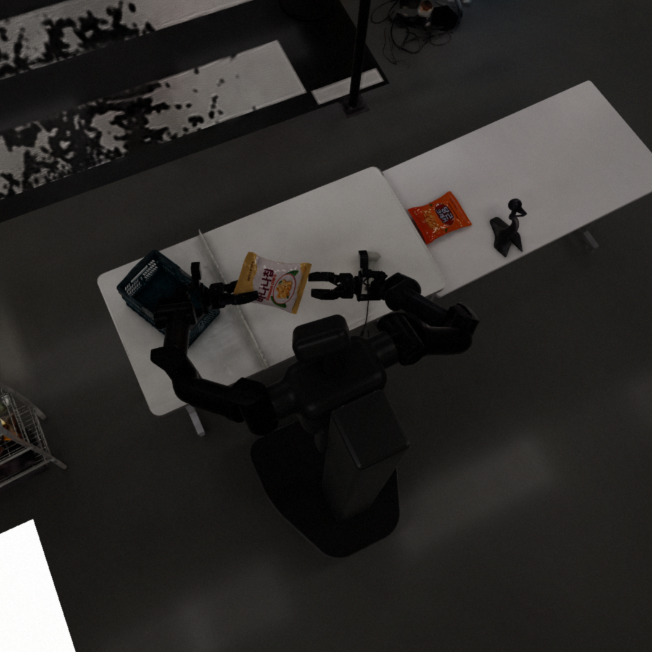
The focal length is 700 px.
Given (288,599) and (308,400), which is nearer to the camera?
(308,400)

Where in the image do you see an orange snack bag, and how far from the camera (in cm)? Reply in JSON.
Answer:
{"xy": [436, 211], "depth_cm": 280.3}

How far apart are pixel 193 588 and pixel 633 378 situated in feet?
7.419

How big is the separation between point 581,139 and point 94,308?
237.2cm

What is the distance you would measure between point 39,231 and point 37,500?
132.1 cm

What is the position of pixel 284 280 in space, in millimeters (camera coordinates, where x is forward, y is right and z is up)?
(2315, -138, 149)

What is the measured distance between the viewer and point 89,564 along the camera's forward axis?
301.1cm

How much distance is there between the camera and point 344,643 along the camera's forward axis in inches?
116.34

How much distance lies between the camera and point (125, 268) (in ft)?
8.765

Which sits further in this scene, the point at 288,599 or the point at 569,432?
the point at 569,432

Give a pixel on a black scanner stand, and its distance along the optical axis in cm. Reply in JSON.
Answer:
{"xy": [504, 237], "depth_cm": 279.2}

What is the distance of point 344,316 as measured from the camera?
2.643 m

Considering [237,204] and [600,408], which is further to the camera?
[237,204]

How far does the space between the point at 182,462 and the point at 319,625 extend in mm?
912

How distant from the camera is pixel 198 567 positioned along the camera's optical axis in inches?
119.21

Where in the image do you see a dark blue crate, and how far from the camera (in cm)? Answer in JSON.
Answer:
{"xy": [163, 284], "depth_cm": 265.0}

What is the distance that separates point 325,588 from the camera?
3023 mm

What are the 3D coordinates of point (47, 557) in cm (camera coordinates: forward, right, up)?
(301.3, -117.8, -97.9)

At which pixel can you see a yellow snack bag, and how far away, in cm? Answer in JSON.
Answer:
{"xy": [284, 276], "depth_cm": 231.0}

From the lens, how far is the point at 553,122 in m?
3.040

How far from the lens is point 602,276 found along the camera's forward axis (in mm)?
3594
